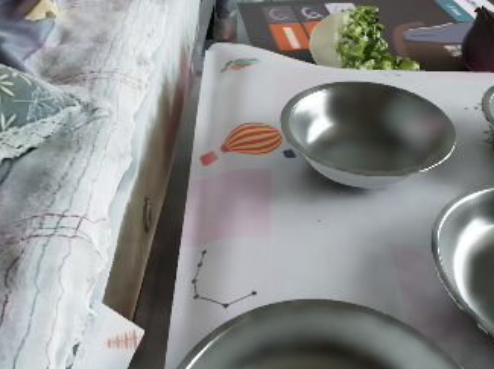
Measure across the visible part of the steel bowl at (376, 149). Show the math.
Real size ≈ 15.6 cm
Edges: (281, 127), (455, 142)
Size in pixels = √((455 - 281)² + (142 - 127)²) = 175 px
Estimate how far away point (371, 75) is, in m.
0.626
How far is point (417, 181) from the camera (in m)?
0.468
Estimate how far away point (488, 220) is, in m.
0.415
